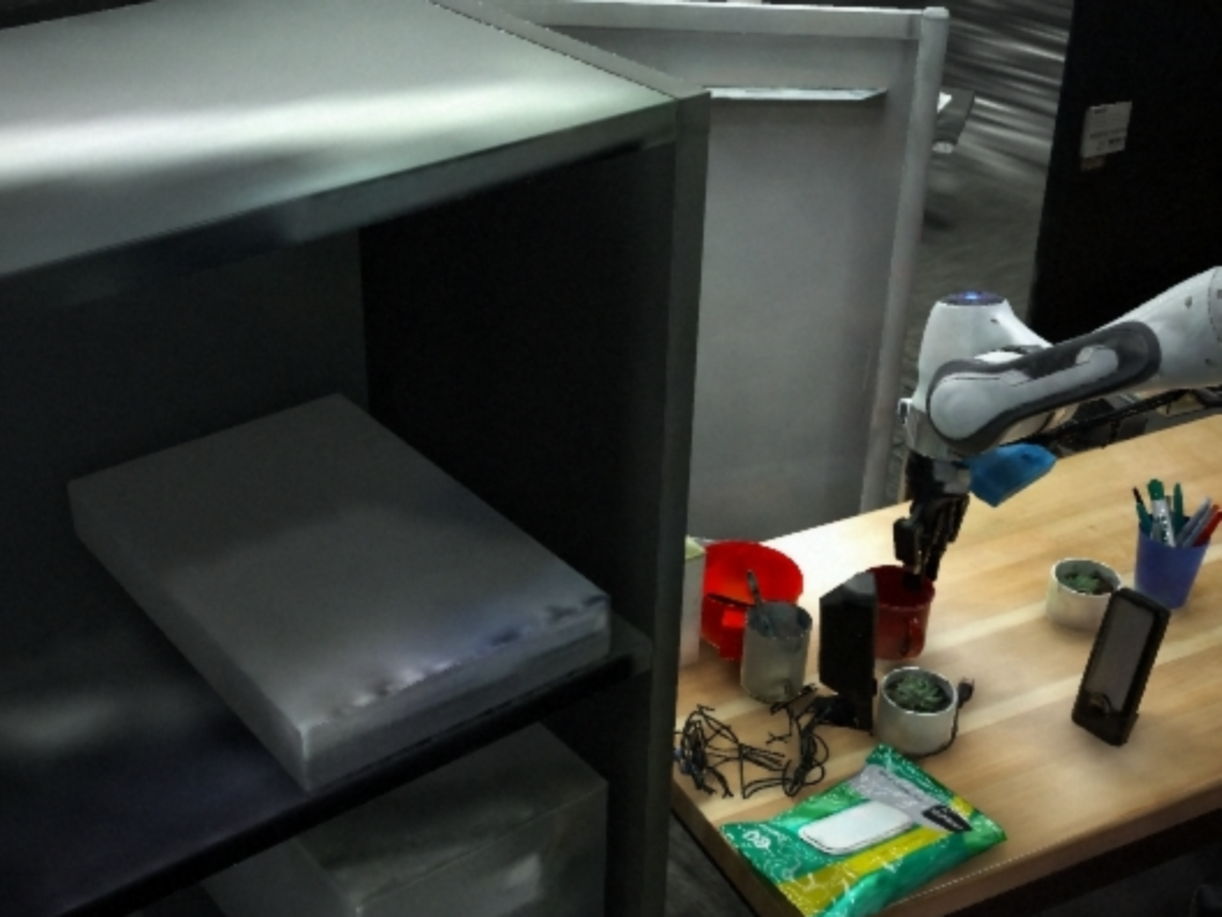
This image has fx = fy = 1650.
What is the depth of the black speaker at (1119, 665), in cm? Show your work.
Real span ≈ 6.4 cm
Edges: (1090, 656), (1149, 676)
Span in pixels = √((1149 − 1090)² + (676 − 656)²) = 62 px
Depth = focal length × real span ÷ span in pixels = 1650 × 6.4 ÷ 62 = 170.3 cm
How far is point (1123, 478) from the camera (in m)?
2.249
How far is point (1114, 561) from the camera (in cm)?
207.7
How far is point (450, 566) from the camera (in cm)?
114.0
